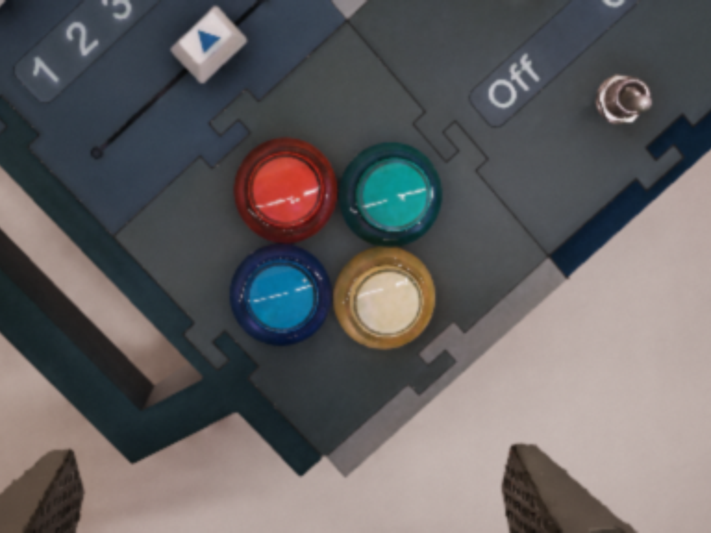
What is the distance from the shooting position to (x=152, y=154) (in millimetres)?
215

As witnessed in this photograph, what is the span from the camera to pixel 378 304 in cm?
21.9

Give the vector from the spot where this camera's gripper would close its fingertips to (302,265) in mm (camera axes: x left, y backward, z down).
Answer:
(7, -106, -34)

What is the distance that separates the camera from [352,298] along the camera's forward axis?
219mm

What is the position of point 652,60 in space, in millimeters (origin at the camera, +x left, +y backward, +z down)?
(-96, -232, -67)

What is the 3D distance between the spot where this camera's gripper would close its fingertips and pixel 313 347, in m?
0.114

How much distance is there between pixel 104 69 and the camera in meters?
0.211

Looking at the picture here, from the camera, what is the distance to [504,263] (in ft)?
0.764

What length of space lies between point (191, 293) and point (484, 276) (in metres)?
0.096

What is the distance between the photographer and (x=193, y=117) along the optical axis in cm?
21.6

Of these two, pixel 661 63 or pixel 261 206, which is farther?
pixel 661 63

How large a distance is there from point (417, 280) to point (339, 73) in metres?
0.070

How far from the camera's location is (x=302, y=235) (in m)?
0.220

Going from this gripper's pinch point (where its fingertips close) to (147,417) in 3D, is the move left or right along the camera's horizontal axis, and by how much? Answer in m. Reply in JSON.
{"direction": "left", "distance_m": 0.058}

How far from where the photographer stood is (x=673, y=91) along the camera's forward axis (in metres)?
0.234

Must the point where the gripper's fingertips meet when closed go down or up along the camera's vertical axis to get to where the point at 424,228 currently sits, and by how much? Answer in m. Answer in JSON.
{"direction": "up", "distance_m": 0.046}

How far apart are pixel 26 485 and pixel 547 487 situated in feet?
0.251

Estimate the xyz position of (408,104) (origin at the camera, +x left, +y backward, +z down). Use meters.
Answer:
(-0.017, -0.224, -0.052)

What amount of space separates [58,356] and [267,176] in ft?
0.292

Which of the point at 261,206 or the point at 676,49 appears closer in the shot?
the point at 261,206

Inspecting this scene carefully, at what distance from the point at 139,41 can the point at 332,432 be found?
5.48 inches

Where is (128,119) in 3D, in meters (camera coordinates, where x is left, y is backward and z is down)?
(0.071, -0.213, -0.046)

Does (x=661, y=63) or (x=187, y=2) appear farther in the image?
(x=661, y=63)

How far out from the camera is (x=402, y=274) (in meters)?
0.221
